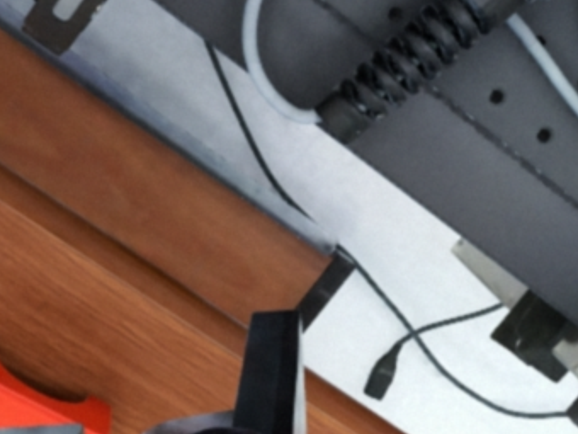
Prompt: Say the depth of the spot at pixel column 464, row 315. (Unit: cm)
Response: approx. 125 cm

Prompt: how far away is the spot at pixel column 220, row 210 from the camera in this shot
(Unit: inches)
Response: approx. 44 in

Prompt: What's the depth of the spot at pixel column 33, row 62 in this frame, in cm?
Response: approx. 106 cm

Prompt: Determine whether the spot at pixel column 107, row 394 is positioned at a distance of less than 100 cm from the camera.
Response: yep

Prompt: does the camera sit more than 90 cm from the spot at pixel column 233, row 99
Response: yep

